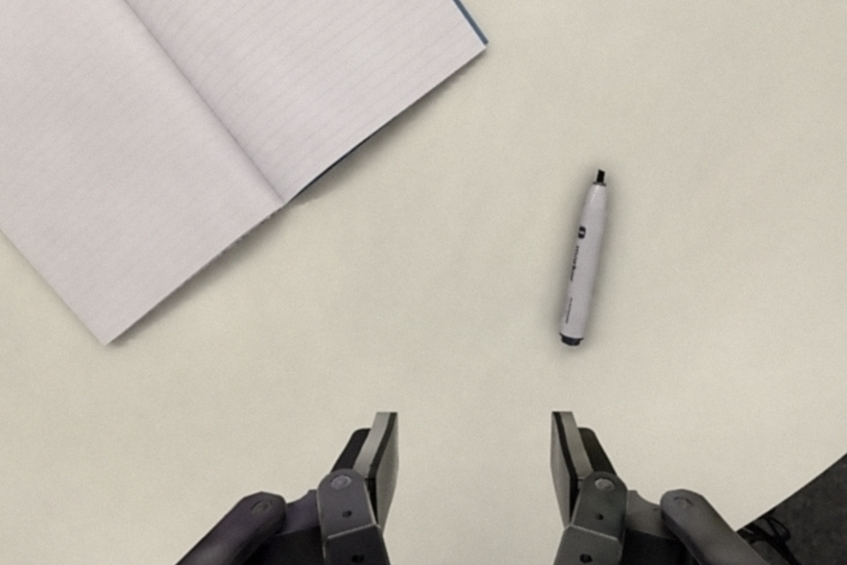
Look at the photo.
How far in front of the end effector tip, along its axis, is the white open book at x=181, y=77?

Approximately 6.8 inches

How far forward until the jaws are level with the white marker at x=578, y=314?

Approximately 6.0 inches

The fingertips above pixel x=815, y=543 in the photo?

Yes

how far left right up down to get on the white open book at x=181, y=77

7.8 inches left, then 6.1 inches up

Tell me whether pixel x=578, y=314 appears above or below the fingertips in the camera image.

Above

